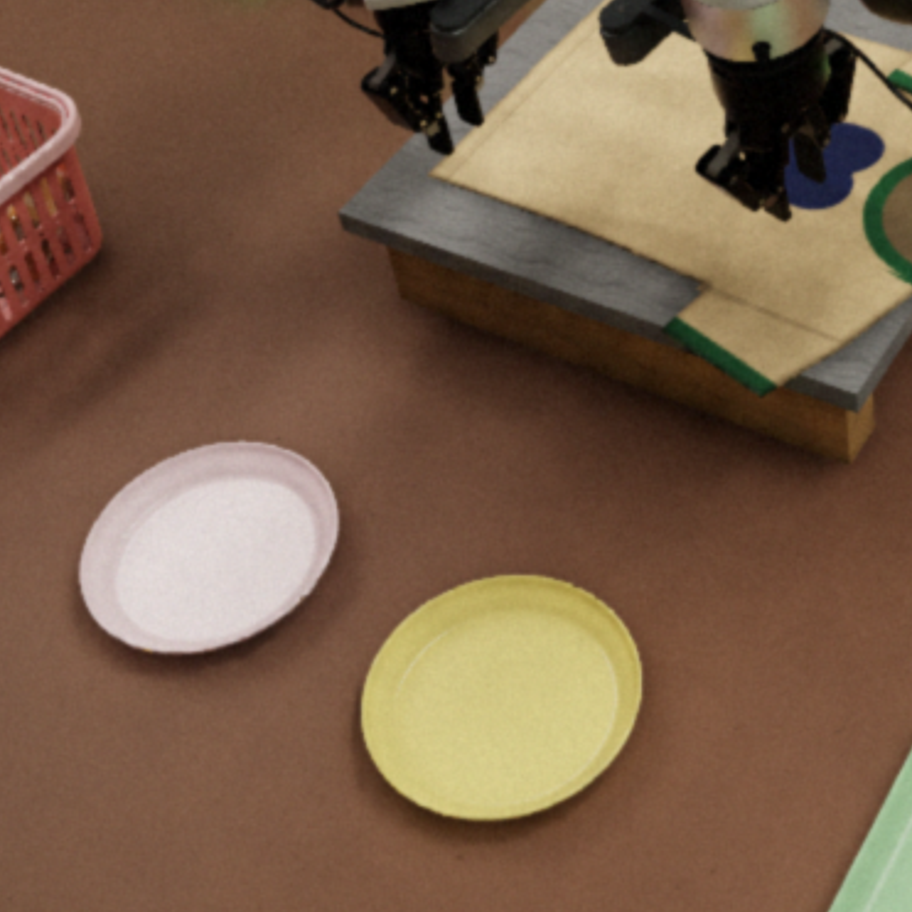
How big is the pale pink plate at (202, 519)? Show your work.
Real span ≈ 19.0 cm
Opposite edges: (88, 608), (329, 488)
Apparent span = √((329 − 88)² + (608 − 488)²) = 269 px
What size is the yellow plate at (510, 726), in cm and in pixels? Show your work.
Real span ≈ 18.7 cm
Opposite edges: (361, 698), (640, 698)
Apparent span = 640 − 361 = 279 px
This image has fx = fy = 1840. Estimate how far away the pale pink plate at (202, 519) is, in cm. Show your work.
Depth = focal length × real span ÷ apparent span = 1840 × 19.0 ÷ 269 = 130.0 cm
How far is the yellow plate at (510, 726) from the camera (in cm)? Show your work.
Depth = focal length × real span ÷ apparent span = 1840 × 18.7 ÷ 279 = 123.3 cm
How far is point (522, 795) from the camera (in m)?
1.17
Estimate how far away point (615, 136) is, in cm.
146.1
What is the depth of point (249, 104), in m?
1.75
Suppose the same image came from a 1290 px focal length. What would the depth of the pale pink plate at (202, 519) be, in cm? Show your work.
Depth = focal length × real span ÷ apparent span = 1290 × 19.0 ÷ 269 = 91.1 cm
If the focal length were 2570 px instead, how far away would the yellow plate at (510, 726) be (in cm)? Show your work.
Depth = focal length × real span ÷ apparent span = 2570 × 18.7 ÷ 279 = 172.3 cm
